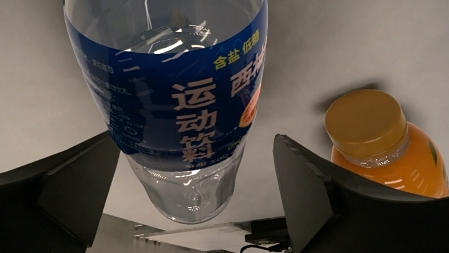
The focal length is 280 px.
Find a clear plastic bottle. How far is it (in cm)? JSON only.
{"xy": [158, 78], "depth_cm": 6.8}
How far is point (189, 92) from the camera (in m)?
0.072
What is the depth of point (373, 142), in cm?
14.7
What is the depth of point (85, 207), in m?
0.113
